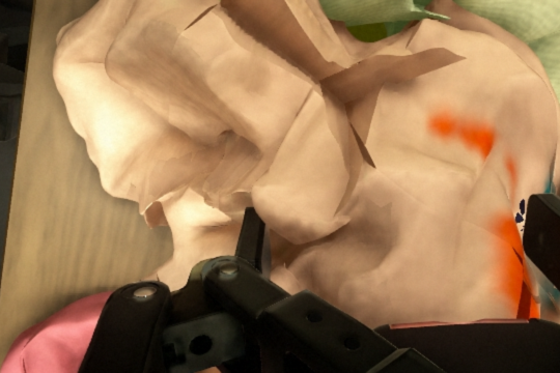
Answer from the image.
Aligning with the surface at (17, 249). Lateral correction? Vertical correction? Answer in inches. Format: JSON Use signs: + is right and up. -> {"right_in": -7.2, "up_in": -2.3}
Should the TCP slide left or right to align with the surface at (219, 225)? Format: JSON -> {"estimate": "left"}
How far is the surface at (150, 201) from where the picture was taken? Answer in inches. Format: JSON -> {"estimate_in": 7.6}
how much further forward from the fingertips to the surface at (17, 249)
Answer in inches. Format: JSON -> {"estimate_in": 2.9}
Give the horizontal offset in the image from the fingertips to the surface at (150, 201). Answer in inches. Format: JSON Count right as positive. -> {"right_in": -3.6}
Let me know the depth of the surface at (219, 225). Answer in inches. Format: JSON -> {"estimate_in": 7.4}
